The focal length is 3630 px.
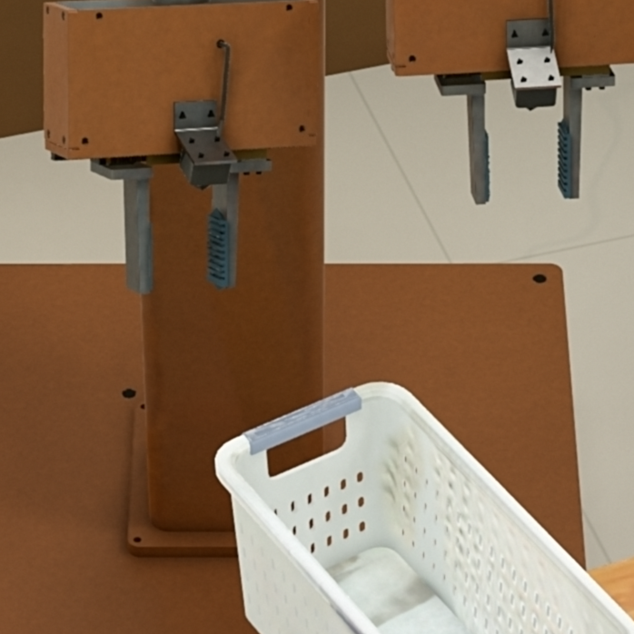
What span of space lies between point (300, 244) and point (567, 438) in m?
0.401

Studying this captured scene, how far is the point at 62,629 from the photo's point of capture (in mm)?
2850

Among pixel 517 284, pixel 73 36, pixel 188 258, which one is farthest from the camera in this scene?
pixel 517 284

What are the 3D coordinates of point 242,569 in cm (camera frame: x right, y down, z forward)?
(-4.5, 15.2, 217.8)

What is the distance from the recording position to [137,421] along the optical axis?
301.5 cm

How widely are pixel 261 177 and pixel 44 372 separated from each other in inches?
18.47

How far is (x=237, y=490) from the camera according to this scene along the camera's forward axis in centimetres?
211.2

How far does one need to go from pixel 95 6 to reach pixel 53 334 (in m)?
1.030

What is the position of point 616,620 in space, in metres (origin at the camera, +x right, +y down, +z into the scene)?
(0.167, 0.170, 2.031)

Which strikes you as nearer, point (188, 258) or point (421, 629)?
point (421, 629)

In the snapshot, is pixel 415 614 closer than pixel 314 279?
Yes

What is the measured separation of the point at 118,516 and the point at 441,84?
902 mm

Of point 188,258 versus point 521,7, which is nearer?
point 521,7

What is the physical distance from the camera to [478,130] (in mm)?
2145

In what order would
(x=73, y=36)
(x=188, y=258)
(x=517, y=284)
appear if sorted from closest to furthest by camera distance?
(x=73, y=36)
(x=188, y=258)
(x=517, y=284)

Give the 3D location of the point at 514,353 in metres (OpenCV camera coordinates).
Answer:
(0.168, 0.031, 3.098)

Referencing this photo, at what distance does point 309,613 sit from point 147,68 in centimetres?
33.1

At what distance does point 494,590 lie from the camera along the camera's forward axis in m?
2.147

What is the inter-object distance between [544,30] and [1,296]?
112.8 centimetres

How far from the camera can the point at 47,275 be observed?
125.06 inches

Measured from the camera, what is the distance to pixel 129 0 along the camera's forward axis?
2.143 meters

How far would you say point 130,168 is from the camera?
2131mm

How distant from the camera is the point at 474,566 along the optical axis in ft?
7.082
